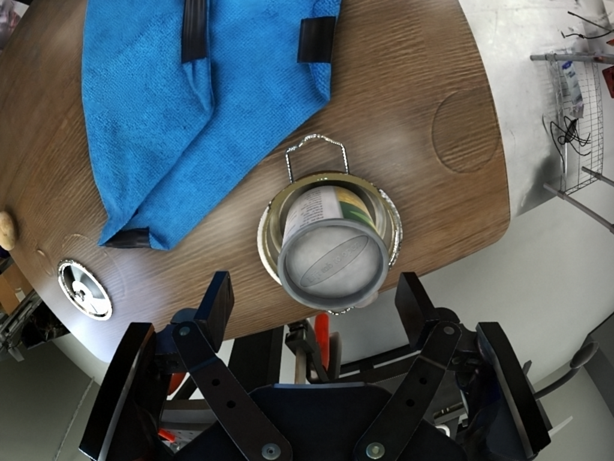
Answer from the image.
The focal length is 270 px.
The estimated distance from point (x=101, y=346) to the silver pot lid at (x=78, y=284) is 14 cm.
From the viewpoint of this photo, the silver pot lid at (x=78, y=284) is 24 cm away.
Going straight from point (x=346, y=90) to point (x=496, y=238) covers 19 cm.
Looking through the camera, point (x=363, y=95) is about 16 cm away.
